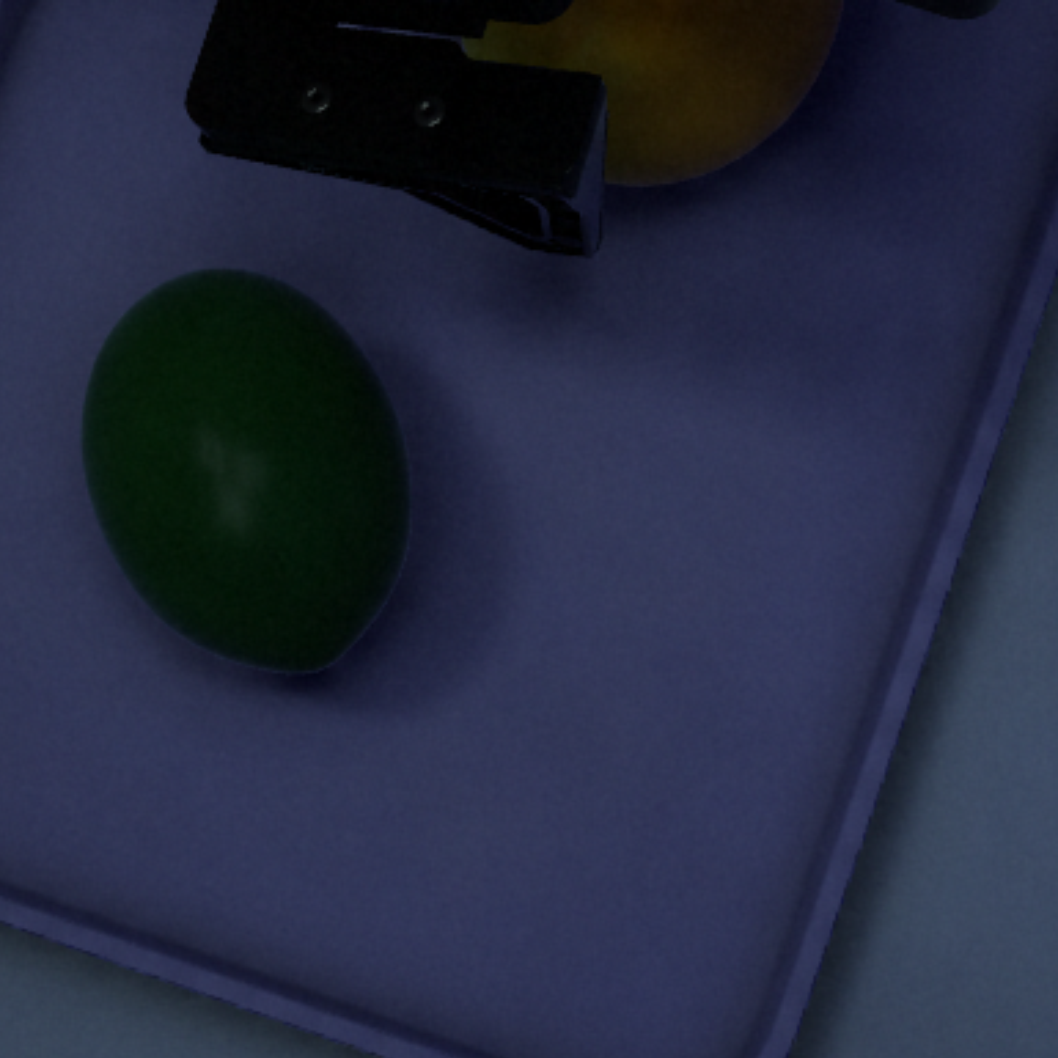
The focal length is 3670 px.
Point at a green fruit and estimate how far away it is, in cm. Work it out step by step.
Position in the image: (215, 498)
Edges: (110, 331), (384, 605)
Span in the image = sqrt((384 - 110)^2 + (605 - 331)^2) = 387 px
Actual span ≈ 6.8 cm
Distance from the camera = focal length * actual span / span in the image = 3670 * 6.8 / 387 = 64.5 cm
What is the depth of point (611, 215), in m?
0.693
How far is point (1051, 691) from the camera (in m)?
0.673
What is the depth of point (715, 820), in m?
0.667
